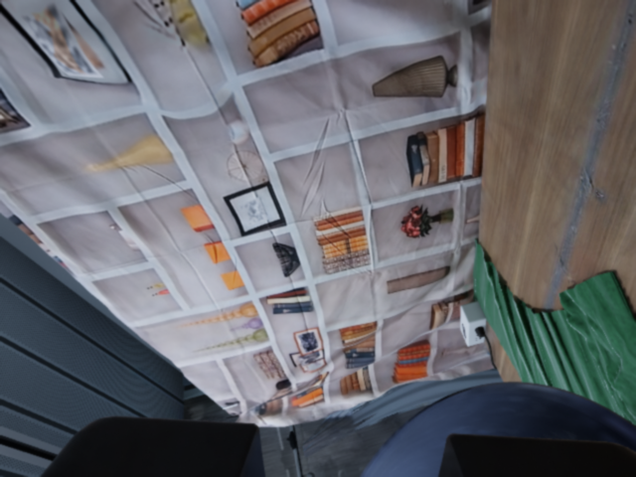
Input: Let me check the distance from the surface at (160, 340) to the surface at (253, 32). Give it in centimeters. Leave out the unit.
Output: 79.1
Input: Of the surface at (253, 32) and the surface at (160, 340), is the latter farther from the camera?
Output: yes
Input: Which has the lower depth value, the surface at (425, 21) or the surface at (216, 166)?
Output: surface at (425, 21)
